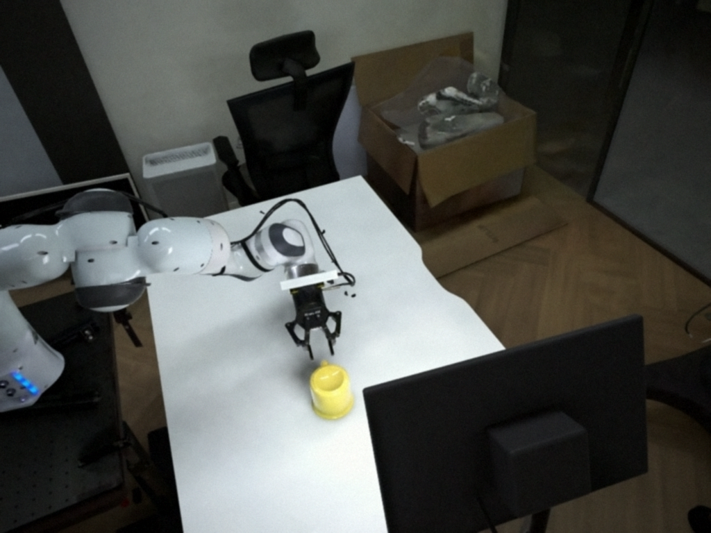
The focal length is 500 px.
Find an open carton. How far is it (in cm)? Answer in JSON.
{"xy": [478, 140], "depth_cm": 252.0}
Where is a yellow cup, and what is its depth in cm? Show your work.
Position in the image: (328, 391)
Opposite edges: (329, 364), (333, 419)
Apparent size = √((333 - 329)² + (419 - 364)²) = 55 px
Physical size ≈ 12.2 cm
Distance = focal length × physical size / apparent size = 500 × 12.2 / 55 = 110.9 cm
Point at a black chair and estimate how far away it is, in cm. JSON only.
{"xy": [275, 155], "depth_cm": 204.3}
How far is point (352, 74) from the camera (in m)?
2.020
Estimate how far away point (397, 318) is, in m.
1.316
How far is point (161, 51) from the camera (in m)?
2.369
